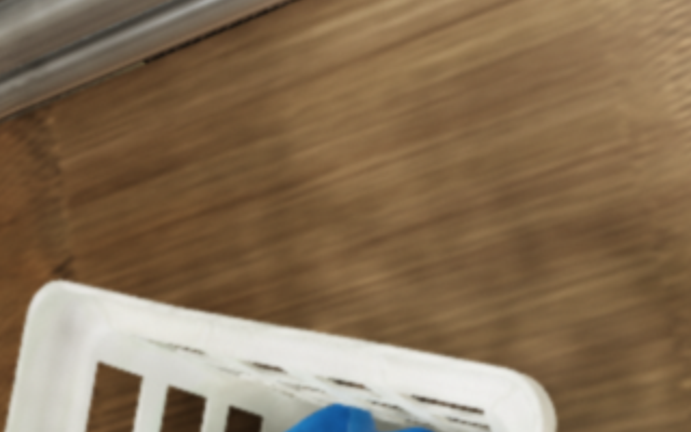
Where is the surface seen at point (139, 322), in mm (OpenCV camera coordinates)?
(-38, 20, 217)

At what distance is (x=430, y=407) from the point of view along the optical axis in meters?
0.207

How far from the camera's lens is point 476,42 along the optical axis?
0.250 meters

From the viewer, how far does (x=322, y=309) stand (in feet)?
0.856

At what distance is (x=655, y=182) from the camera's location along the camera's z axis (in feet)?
0.758

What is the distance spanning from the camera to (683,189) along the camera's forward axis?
0.749 feet

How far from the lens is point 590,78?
0.782 feet

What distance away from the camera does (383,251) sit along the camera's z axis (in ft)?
0.839

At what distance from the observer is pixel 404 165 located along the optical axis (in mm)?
255

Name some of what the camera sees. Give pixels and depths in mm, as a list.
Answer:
- white basket (85, 316): 222 mm

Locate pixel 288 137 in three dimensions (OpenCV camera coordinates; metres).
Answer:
(-0.013, -0.018, 0.268)
